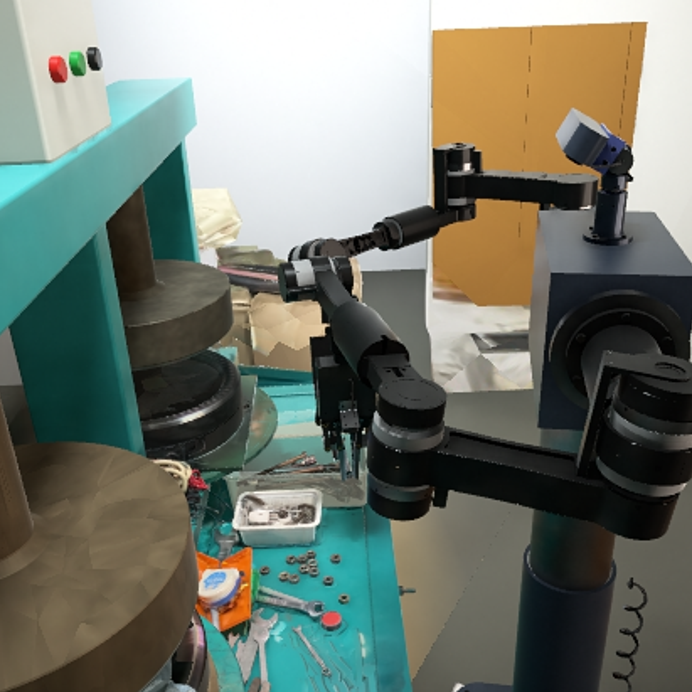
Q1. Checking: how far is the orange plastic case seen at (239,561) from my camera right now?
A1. 1.30m

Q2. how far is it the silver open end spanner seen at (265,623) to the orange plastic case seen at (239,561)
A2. 0.13m

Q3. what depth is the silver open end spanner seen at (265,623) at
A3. 1.20m

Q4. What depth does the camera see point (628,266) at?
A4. 0.98m

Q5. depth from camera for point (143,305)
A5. 1.34m

